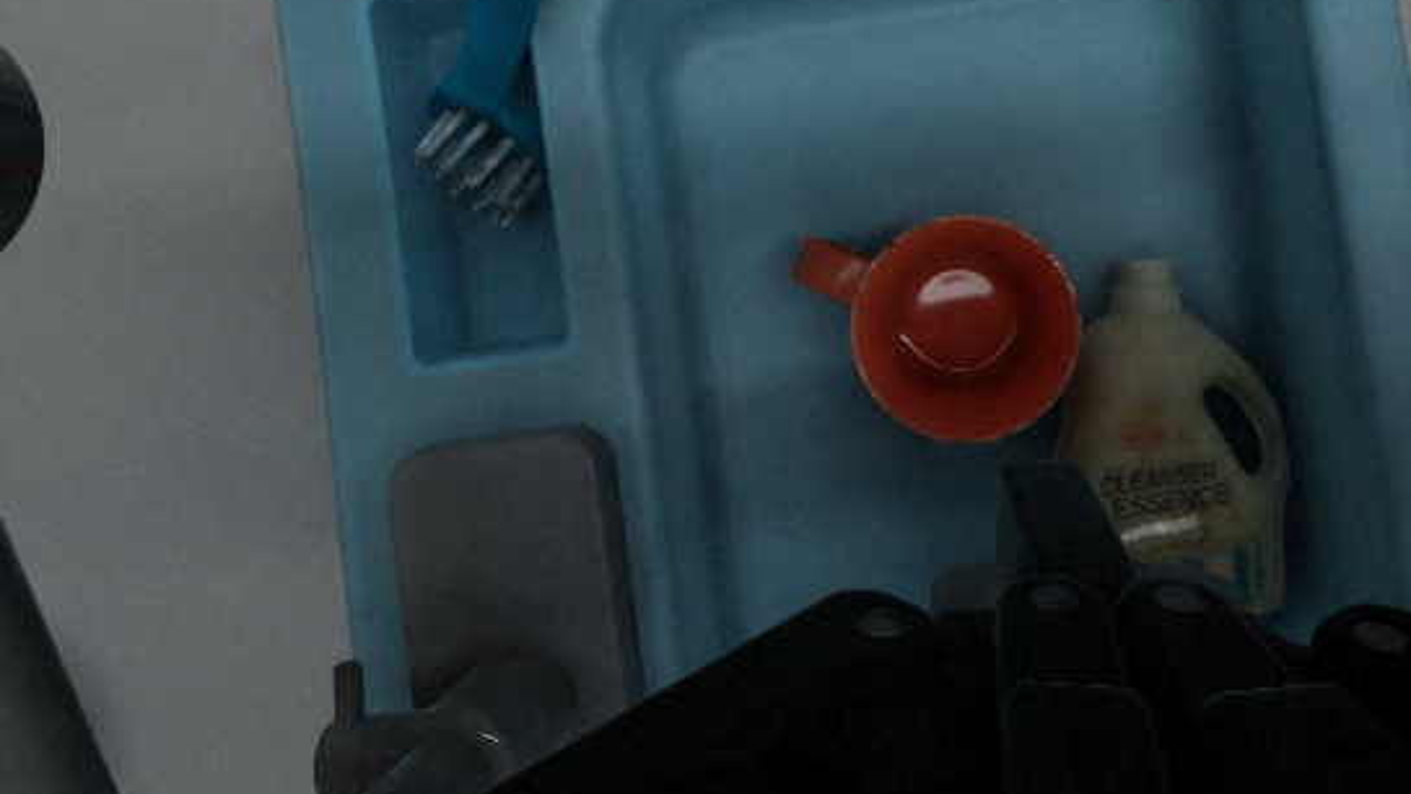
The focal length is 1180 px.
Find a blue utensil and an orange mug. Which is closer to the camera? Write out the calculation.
Blue utensil: pixel (496, 120), depth ≈ 28.5 cm
Orange mug: pixel (997, 317), depth ≈ 33.5 cm
Depths: 28.5 < 33.5
Closer to the camera: blue utensil
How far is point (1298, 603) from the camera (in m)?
0.318
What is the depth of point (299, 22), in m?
0.291
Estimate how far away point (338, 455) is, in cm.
28.7
